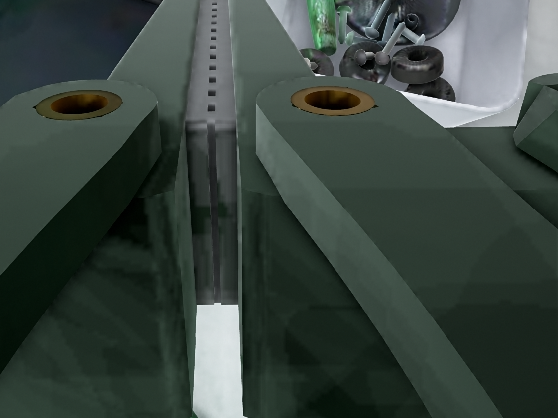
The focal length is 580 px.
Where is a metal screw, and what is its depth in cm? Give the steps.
Location: (373, 32)
Edge pixels: (368, 37), (390, 6)
Size in pixels = sqrt((390 - 368)^2 + (37 - 6)^2) = 38 px
Real size: about 1.5 cm
Distance = focal length * real size / size in pixels = 580 * 1.5 / 38 = 22.9 cm
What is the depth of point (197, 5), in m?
0.090
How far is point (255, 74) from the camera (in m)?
0.061
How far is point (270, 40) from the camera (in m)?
0.072
